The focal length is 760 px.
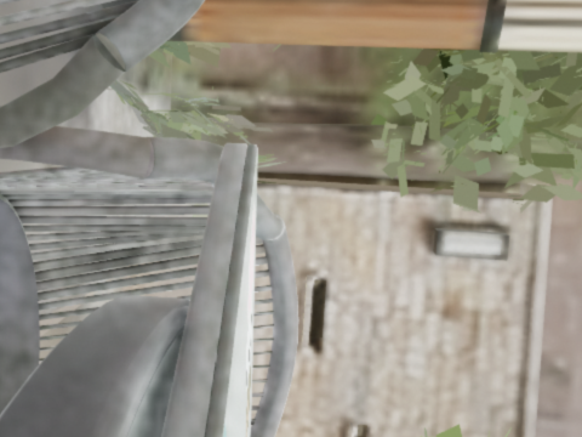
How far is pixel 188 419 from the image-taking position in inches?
9.41

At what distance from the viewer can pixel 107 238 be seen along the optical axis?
3.290 ft

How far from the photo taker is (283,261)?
1.12 m

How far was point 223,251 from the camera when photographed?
12.33 inches

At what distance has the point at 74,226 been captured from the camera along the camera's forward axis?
96.5 cm

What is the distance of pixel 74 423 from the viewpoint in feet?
0.60
